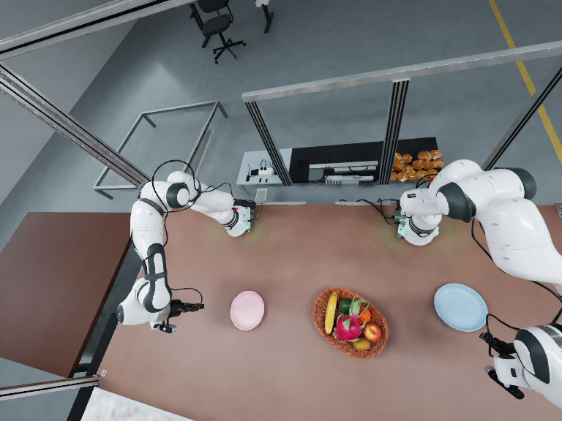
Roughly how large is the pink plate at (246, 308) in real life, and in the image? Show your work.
True span ~ 19.4 cm
Edges: (230, 310), (264, 310)
Span in the image = 264 - 230 = 34 px
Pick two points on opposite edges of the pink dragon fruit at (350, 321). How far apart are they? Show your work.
True span ~ 20.6 cm
Edges: (343, 342), (359, 300)
Span in the image = sqrt((359 - 343)**2 + (342 - 300)**2) = 45 px
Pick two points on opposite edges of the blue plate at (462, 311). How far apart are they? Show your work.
True span ~ 19.7 cm
Edges: (445, 322), (476, 292)
Span in the image = sqrt((476 - 445)**2 + (322 - 292)**2) = 43 px
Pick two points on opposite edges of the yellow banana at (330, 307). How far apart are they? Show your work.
True span ~ 19.1 cm
Edges: (327, 333), (333, 291)
Span in the image = sqrt((333 - 327)**2 + (333 - 291)**2) = 42 px
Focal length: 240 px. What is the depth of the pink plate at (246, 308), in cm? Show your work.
Depth = focal length * true span / span in the image = 240 * 19.4 / 34 = 136.9 cm
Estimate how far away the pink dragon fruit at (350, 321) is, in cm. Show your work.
Depth = focal length * true span / span in the image = 240 * 20.6 / 45 = 109.9 cm
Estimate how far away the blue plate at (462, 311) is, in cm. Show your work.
Depth = focal length * true span / span in the image = 240 * 19.7 / 43 = 110.0 cm
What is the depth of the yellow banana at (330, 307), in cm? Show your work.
Depth = focal length * true span / span in the image = 240 * 19.1 / 42 = 109.1 cm
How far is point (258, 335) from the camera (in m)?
1.263
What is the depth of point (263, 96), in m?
1.423
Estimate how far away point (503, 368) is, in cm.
64.2
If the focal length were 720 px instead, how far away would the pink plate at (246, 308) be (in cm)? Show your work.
Depth = focal length * true span / span in the image = 720 * 19.4 / 34 = 410.8 cm
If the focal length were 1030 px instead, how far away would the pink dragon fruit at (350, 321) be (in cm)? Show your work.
Depth = focal length * true span / span in the image = 1030 * 20.6 / 45 = 471.5 cm
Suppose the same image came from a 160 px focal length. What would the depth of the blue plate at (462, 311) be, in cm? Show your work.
Depth = focal length * true span / span in the image = 160 * 19.7 / 43 = 73.3 cm
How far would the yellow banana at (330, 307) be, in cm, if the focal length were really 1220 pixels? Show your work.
Depth = focal length * true span / span in the image = 1220 * 19.1 / 42 = 554.8 cm
